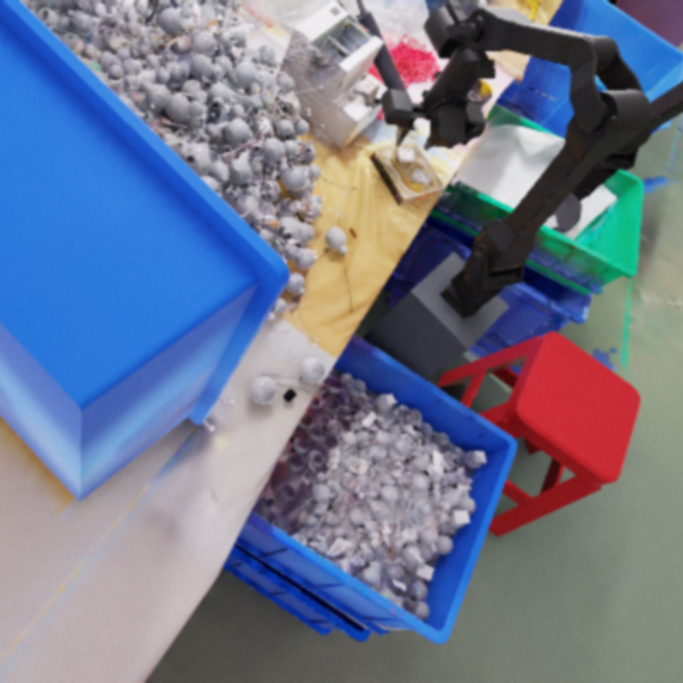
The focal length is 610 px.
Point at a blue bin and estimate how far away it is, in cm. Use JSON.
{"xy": [385, 381], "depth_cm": 120.1}
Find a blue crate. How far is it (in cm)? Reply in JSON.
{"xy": [108, 270], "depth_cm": 47.1}
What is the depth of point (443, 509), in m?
1.094
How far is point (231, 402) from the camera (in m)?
0.842
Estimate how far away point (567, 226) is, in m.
1.658
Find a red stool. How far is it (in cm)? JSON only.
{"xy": [586, 402], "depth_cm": 139.8}
